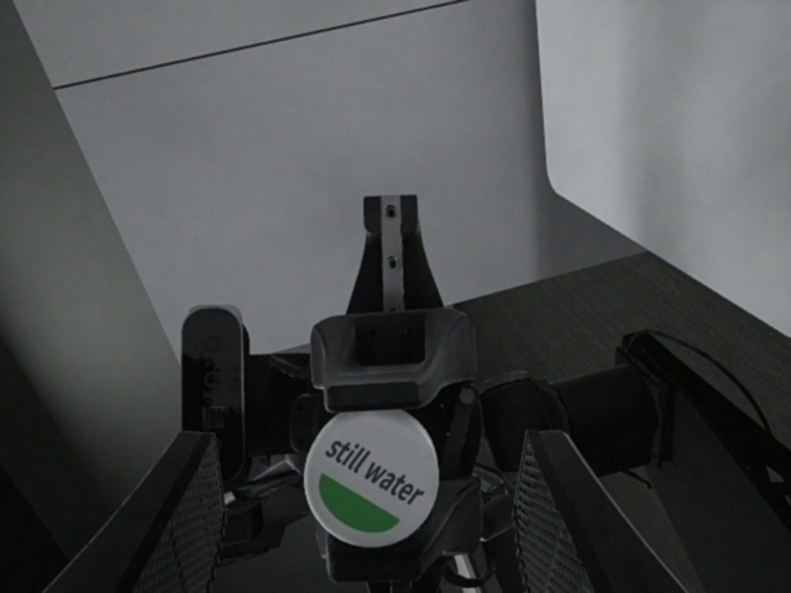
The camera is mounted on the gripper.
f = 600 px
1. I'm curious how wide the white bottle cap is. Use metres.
0.030
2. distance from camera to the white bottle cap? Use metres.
0.135
